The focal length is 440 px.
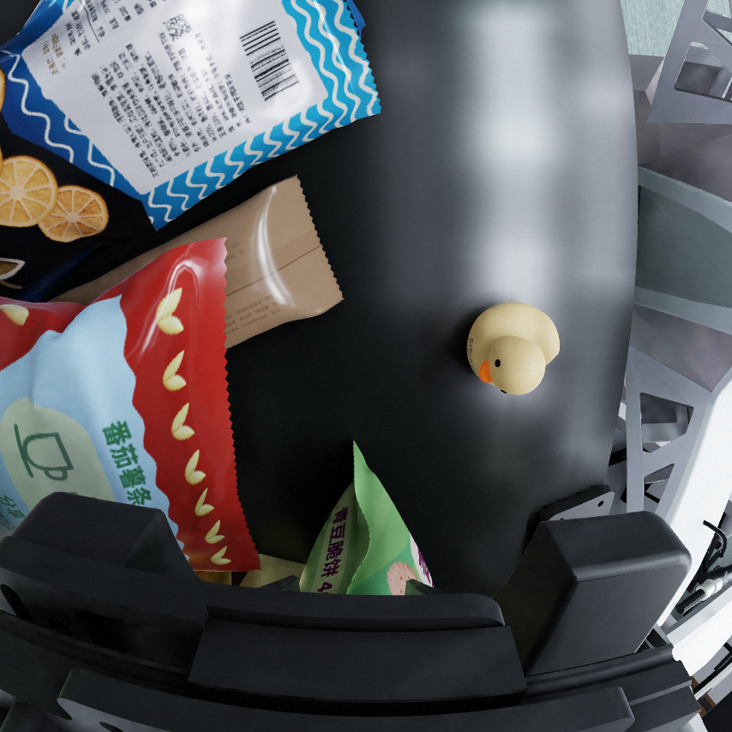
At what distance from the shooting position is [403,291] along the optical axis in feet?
0.67

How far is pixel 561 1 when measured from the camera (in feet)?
0.52

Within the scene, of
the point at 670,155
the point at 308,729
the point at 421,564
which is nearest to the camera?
the point at 308,729

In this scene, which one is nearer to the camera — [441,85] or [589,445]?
[441,85]

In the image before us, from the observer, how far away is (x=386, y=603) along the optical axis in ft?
0.12

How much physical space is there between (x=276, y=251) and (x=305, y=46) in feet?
0.27

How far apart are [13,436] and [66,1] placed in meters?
0.13

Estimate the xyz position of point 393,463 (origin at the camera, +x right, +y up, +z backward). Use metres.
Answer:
(0.015, -0.054, -0.242)

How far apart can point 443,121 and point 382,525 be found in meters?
0.19

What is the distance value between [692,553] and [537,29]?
1.343 feet

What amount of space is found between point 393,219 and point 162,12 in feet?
0.42

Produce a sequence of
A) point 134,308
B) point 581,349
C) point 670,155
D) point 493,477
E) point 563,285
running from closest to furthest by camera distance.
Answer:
point 134,308 < point 563,285 < point 581,349 < point 493,477 < point 670,155

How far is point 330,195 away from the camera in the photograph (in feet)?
0.58

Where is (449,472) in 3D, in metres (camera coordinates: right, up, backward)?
(0.050, -0.064, -0.256)

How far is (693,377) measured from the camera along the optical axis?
350 millimetres

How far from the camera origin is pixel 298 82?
135 millimetres

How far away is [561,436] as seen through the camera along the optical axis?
27.1 centimetres

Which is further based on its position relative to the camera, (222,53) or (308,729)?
(222,53)

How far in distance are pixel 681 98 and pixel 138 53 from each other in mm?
415

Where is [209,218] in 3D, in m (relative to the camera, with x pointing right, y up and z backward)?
(-0.065, 0.061, -0.168)

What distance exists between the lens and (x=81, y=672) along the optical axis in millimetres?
26

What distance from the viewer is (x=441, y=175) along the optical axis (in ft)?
0.61
